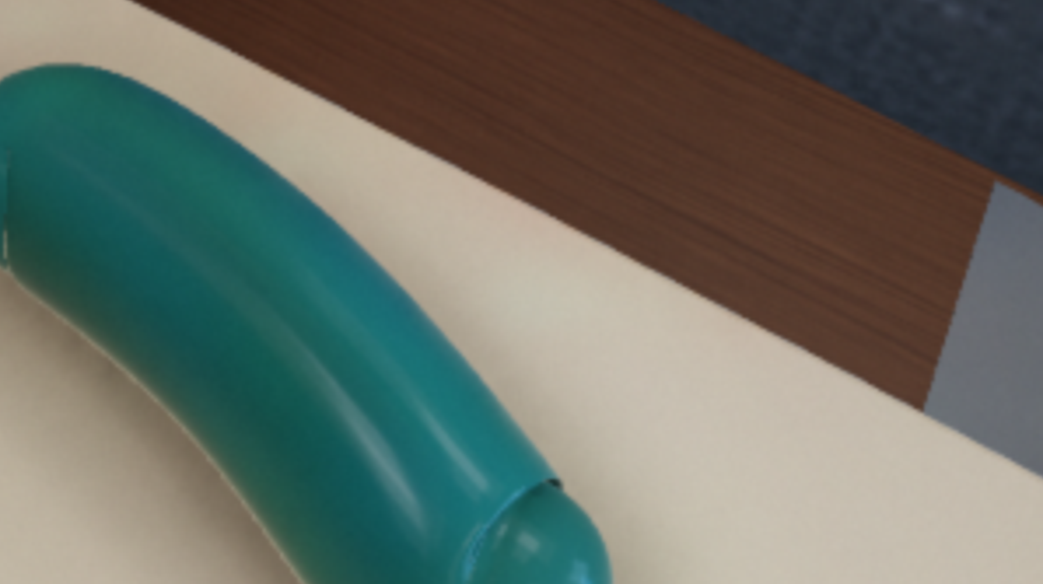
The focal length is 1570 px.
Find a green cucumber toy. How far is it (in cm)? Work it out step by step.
Location: (201, 298)
Edges: (204, 454), (391, 276)
Span in pixels = √((391 - 204)² + (454 - 276)²) = 258 px
True span ≈ 2.1 cm
Distance from the camera = focal length · true span / span in pixels = 1570 · 2.1 / 258 = 12.8 cm
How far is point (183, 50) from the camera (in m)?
0.160
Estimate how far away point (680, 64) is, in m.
0.299
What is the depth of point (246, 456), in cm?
12.3
